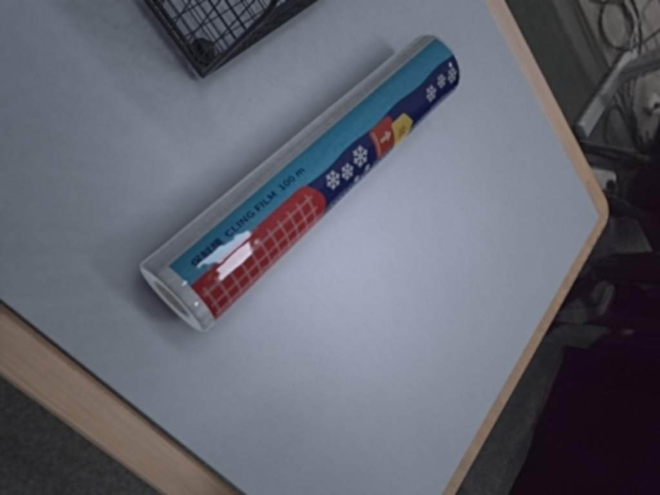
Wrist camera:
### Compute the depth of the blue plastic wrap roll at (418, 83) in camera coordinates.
About 379 mm.

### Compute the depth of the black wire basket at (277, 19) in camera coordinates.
About 320 mm.

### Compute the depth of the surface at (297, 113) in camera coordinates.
About 386 mm.

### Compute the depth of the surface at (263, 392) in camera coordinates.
About 366 mm.

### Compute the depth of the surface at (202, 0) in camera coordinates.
About 336 mm.

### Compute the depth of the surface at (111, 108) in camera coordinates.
About 312 mm.

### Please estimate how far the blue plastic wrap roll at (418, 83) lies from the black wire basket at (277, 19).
The distance is about 121 mm.

